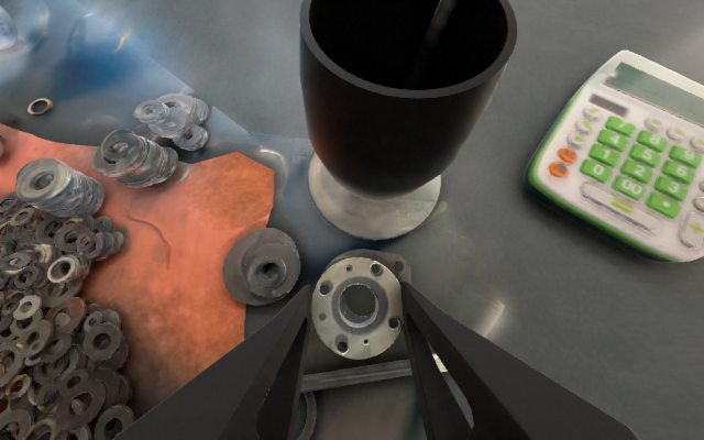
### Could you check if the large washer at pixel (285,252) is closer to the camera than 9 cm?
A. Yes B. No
B

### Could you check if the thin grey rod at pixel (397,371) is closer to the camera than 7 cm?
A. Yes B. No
B

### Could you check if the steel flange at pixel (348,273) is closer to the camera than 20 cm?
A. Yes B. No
A

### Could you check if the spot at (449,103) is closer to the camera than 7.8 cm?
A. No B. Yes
B

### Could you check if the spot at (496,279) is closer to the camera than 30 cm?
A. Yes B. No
A

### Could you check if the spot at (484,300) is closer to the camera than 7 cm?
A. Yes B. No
B

